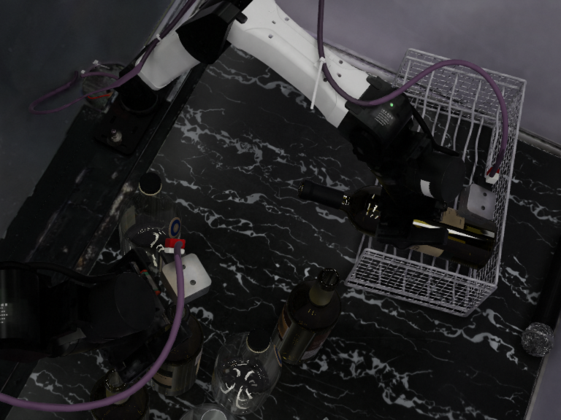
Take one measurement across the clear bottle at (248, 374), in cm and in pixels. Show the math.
Physical size ≈ 8.8 cm
Edges: (216, 355), (272, 389)
Size in the image = sqrt((272 - 216)^2 + (389 - 355)^2) = 66 px
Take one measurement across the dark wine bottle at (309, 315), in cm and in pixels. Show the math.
Physical size ≈ 7.2 cm
Edges: (285, 303), (333, 327)
Size in the image = sqrt((333 - 285)^2 + (327 - 303)^2) = 54 px
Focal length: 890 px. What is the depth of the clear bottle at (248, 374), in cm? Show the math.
Distance from the camera = focal length * physical size / size in the image = 890 * 8.8 / 66 = 118.7 cm
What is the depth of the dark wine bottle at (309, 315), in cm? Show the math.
Distance from the camera = focal length * physical size / size in the image = 890 * 7.2 / 54 = 118.7 cm
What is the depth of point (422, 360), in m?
1.392
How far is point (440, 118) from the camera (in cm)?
158.0
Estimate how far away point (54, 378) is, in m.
1.304
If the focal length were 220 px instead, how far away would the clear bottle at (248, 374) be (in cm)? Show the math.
Distance from the camera = focal length * physical size / size in the image = 220 * 8.8 / 66 = 29.3 cm
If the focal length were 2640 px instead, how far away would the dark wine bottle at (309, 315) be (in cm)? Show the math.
Distance from the camera = focal length * physical size / size in the image = 2640 * 7.2 / 54 = 352.0 cm
